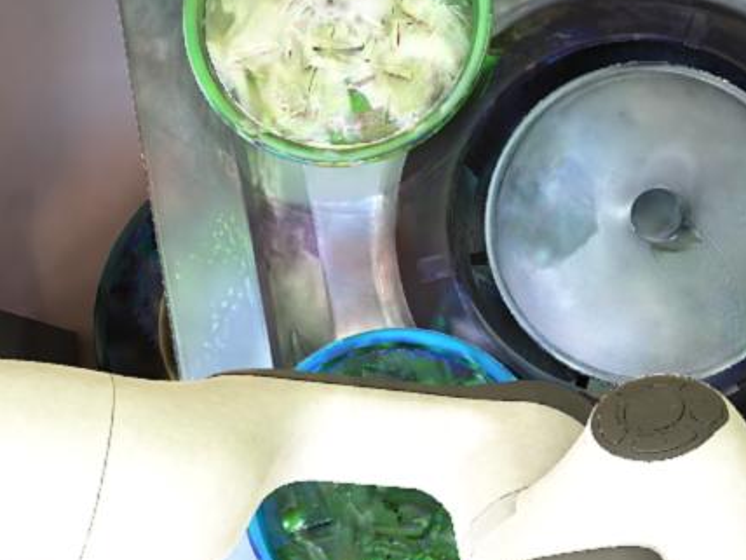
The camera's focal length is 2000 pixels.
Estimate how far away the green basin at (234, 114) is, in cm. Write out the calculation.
True size ≈ 24.0 cm
Opposite edges: (183, 14), (492, 14)
Apparent size = 492 − 183 = 309 px
Distance = focal length × true size ÷ apparent size = 2000 × 24.0 ÷ 309 = 155.3 cm
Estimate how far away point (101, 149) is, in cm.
239.8
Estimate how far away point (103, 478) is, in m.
0.98
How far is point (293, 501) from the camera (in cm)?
150.7
